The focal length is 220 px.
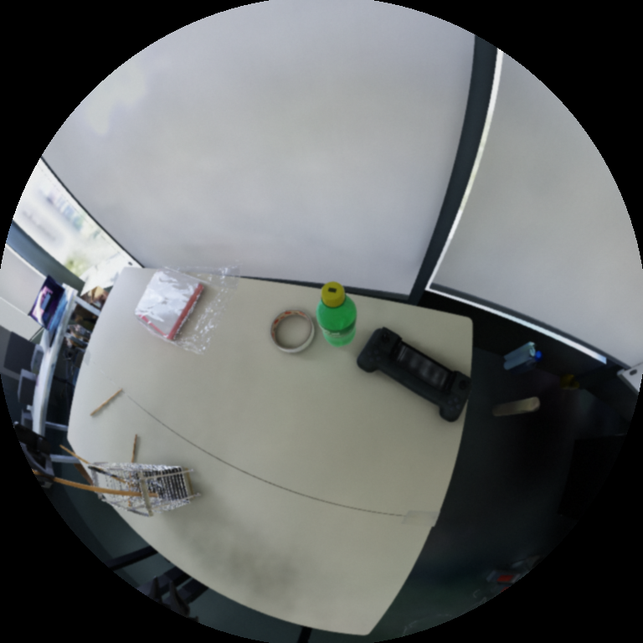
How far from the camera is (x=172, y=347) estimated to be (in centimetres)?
46.7

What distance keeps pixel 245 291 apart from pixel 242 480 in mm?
405

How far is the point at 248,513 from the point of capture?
11.82 inches

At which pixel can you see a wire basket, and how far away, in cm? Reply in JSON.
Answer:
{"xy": [187, 492], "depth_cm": 29.3}

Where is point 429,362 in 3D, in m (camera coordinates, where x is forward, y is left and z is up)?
(0.348, -0.183, -0.069)

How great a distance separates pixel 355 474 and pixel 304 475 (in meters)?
0.088

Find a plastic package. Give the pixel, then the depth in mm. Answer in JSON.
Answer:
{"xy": [187, 295], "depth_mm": 487}

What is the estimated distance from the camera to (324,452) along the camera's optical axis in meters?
0.341

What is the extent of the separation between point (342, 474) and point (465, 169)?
0.632m

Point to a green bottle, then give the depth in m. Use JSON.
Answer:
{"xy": [345, 321], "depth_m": 0.310}

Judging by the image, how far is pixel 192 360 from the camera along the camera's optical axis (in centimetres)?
44.6

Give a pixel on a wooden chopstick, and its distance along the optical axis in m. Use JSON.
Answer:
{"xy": [137, 493], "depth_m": 0.196}

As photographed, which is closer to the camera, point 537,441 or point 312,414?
point 312,414

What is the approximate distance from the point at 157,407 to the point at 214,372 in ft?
0.638

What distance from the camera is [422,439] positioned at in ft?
1.063

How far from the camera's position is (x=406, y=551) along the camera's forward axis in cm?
23.2

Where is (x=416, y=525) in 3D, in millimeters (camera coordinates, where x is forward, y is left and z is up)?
(255, -169, -362)

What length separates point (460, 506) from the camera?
741 mm

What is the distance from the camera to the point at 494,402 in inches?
37.14

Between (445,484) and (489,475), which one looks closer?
(445,484)

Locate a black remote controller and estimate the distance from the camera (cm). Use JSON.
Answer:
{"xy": [384, 352], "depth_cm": 36.5}

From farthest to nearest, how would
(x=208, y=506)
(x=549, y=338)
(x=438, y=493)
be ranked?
(x=549, y=338)
(x=208, y=506)
(x=438, y=493)
